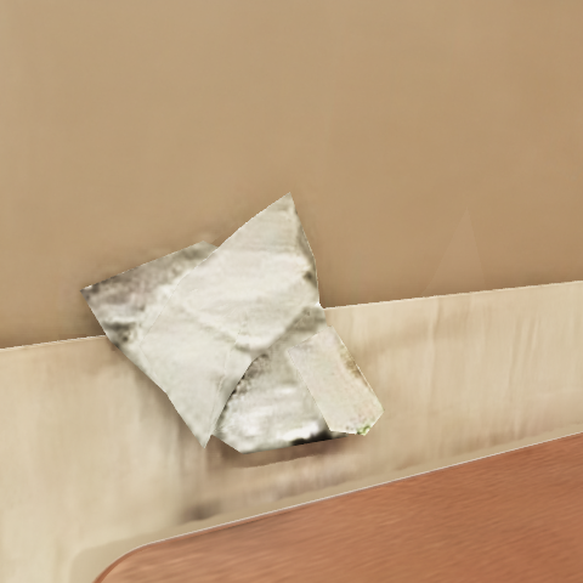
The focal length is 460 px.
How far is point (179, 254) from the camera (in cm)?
9.8
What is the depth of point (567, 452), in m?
0.10
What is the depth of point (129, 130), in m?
0.10
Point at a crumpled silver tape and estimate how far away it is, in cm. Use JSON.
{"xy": [236, 295], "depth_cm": 10.0}
